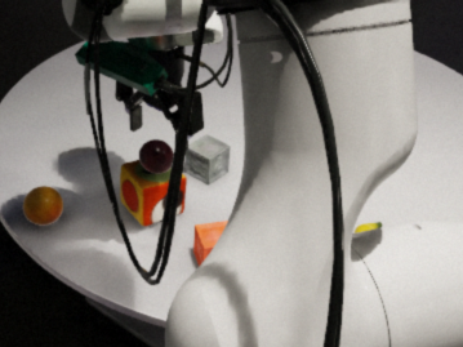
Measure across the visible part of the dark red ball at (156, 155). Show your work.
Physical span ≈ 5.2 cm
Edge pixels: (156, 139), (156, 174)
Span in pixels = 174 - 139 = 35 px
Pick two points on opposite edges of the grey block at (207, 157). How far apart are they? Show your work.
Physical span ≈ 7.5 cm
Edge pixels: (197, 179), (217, 139)
Span in pixels = √((217 - 197)² + (179 - 139)²) = 45 px
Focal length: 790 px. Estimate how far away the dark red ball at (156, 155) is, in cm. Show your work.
Depth = focal length × physical span / span in pixels = 790 × 5.2 / 35 = 117.4 cm
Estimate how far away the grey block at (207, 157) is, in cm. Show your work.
Depth = focal length × physical span / span in pixels = 790 × 7.5 / 45 = 131.7 cm
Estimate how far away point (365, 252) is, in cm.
51.7
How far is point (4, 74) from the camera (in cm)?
206.1
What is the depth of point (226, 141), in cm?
142.8
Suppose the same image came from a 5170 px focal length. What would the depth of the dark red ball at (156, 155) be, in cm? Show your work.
Depth = focal length × physical span / span in pixels = 5170 × 5.2 / 35 = 768.1 cm
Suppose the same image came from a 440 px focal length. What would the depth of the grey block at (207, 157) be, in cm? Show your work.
Depth = focal length × physical span / span in pixels = 440 × 7.5 / 45 = 73.3 cm
